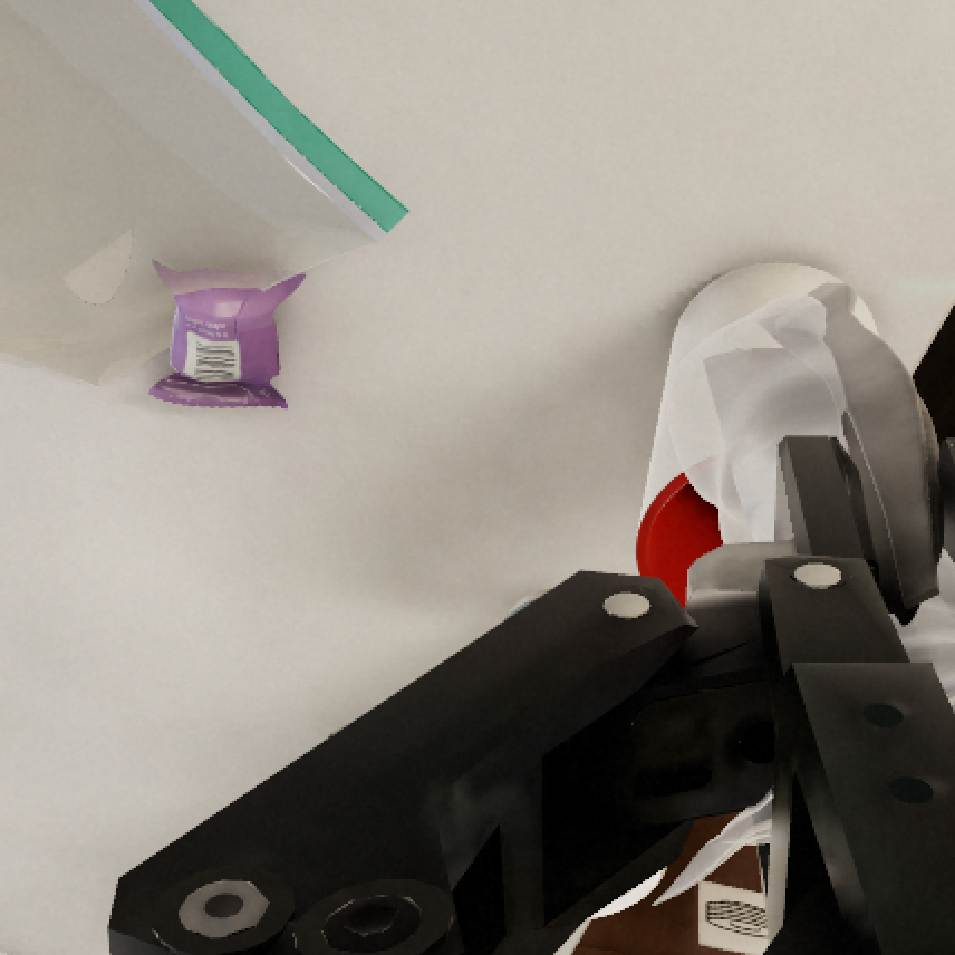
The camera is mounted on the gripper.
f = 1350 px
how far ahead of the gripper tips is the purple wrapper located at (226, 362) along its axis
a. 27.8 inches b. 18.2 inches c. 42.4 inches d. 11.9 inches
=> d. 11.9 inches
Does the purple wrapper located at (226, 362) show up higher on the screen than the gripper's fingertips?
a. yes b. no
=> a. yes
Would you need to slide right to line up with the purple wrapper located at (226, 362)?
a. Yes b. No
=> b. No
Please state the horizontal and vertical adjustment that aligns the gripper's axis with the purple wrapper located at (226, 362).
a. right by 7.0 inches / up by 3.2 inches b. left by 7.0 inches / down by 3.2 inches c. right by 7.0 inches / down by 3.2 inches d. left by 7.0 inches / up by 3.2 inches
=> b. left by 7.0 inches / down by 3.2 inches
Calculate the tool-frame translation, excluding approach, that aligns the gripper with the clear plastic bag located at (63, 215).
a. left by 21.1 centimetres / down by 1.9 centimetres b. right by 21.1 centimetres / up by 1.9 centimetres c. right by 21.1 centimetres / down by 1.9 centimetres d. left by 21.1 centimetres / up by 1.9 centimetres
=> a. left by 21.1 centimetres / down by 1.9 centimetres
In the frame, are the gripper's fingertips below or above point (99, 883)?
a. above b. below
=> a. above
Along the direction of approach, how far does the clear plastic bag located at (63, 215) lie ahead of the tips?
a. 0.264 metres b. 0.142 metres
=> a. 0.264 metres
